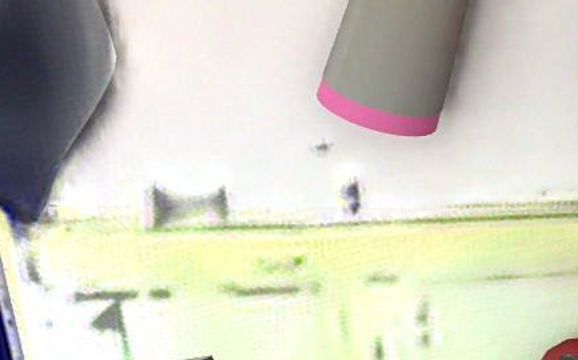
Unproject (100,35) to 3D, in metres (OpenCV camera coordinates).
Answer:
(-0.083, -0.064, 0.372)

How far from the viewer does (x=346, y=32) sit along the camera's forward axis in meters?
0.331

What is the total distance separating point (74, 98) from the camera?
38.1cm

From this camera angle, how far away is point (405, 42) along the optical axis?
1.041 feet

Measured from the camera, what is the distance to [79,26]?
1.218 feet

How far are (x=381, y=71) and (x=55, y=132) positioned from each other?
0.525ft

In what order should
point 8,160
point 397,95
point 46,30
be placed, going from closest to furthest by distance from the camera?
point 397,95 < point 46,30 < point 8,160

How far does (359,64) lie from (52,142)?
0.509ft

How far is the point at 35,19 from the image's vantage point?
364 mm

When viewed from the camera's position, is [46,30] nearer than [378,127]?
No

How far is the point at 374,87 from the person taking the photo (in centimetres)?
32.5

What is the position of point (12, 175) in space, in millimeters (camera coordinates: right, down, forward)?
(-135, -2, 410)

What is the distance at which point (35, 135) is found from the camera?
0.391 meters

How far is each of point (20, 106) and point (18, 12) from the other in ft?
0.148

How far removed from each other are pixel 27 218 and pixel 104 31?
108 millimetres

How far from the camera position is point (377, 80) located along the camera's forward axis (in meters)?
0.324

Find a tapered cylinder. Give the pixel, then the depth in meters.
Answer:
(425, 12), 0.314 meters

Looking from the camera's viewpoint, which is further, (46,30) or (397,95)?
(46,30)
